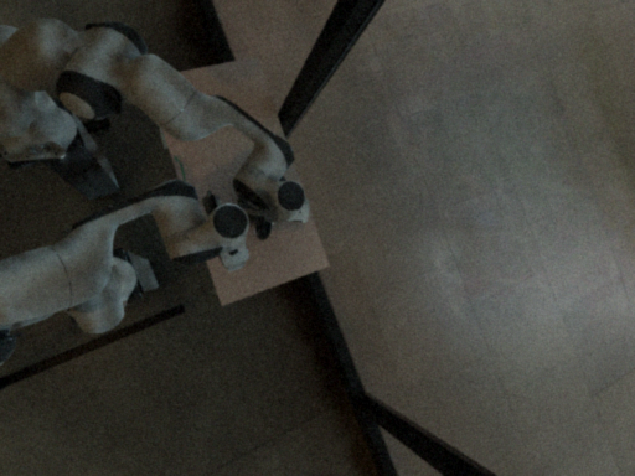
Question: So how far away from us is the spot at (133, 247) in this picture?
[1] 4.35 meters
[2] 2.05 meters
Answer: [2]

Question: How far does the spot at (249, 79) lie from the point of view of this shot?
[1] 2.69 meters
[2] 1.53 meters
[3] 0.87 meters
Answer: [2]

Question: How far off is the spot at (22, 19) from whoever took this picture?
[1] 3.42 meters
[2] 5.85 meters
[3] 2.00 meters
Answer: [3]

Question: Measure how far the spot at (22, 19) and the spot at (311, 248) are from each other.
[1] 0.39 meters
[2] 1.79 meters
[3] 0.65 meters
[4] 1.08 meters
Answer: [2]

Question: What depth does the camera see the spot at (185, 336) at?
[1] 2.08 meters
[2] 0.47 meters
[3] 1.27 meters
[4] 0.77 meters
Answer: [1]

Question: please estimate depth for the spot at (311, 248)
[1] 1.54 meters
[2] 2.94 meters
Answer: [1]

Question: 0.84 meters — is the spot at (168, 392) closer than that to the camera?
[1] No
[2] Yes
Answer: [1]

